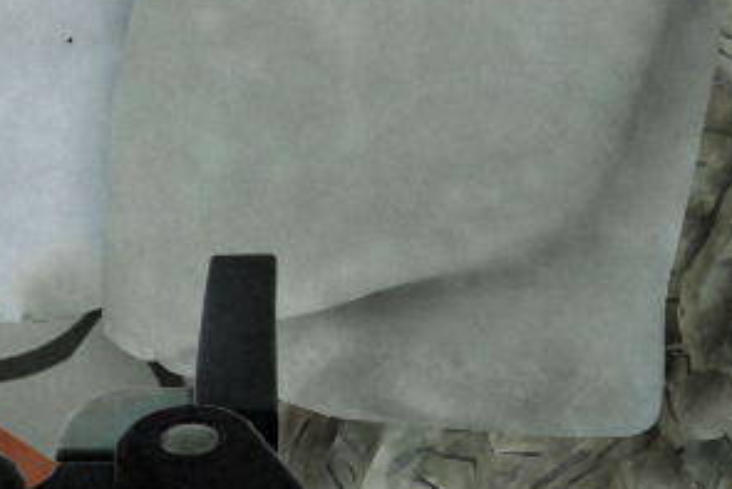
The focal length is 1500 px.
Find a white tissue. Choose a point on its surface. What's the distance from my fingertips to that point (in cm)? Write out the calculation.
Where the fingertips would meet: pixel (529, 318), depth ≈ 16.7 cm
White tissue: pixel (462, 105), depth ≈ 18.9 cm
Ahead = object depth - fingertip depth = 18.9 - 16.7 = 2.2 cm
Right of the fingertips ≈ -0.4 cm
Down from the fingertips ≈ -2.4 cm
Straight-line distance = sqrt(ahead^2 + right^2 + down^2) = sqrt(2.2^2 + (-0.4)^2 + (-2.4)^2) = 3.3 cm
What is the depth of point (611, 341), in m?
0.200
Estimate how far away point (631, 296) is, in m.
0.198
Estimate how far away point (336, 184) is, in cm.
19.6
